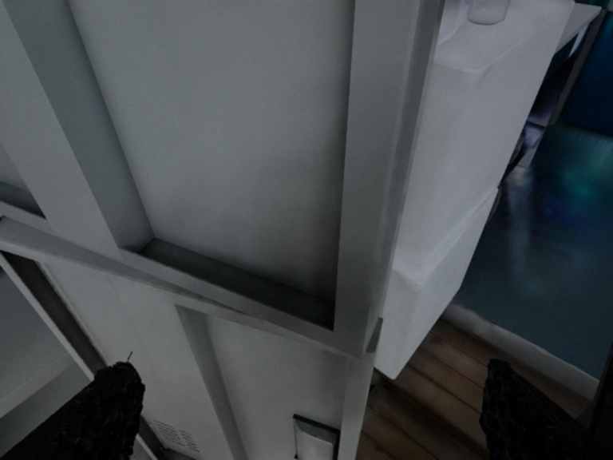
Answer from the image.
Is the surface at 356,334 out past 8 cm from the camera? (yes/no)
yes

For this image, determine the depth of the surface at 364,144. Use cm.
8.9 cm

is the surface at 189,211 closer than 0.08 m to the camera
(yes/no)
no

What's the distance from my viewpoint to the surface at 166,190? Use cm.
16.6 cm

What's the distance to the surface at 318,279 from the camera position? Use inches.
6.3 in

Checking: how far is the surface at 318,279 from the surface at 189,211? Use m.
0.061 m

